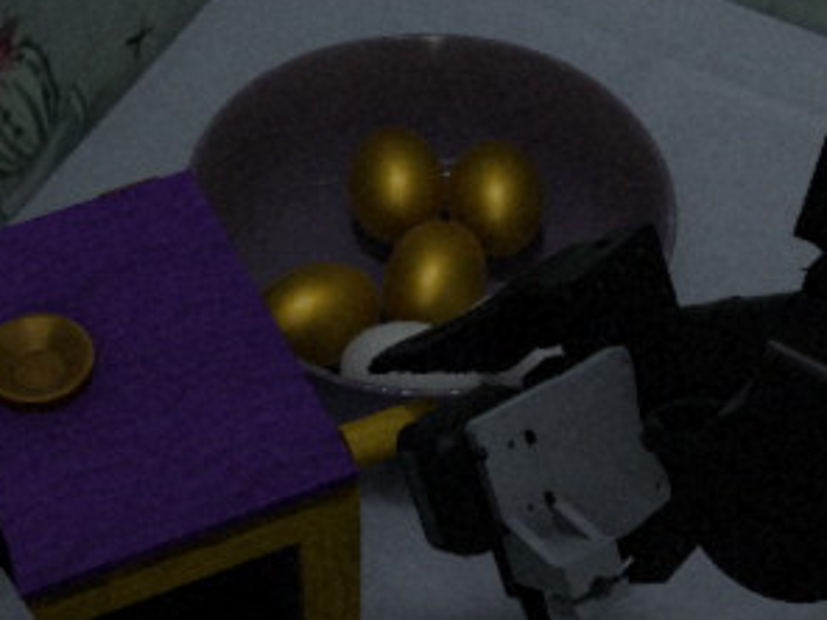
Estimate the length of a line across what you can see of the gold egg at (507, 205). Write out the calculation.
Actual span ~ 4.9 cm
Opposite edges: (458, 156), (536, 234)
Apparent span = sqrt((536 - 458)**2 + (234 - 156)**2) = 110 px
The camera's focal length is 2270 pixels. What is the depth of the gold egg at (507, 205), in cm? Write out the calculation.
Depth = focal length * actual span / apparent span = 2270 * 4.9 / 110 = 101.1 cm
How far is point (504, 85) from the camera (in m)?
1.033
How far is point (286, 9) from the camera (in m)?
1.149
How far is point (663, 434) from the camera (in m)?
0.628
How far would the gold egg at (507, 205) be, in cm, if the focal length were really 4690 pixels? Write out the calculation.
Depth = focal length * actual span / apparent span = 4690 * 4.9 / 110 = 208.9 cm
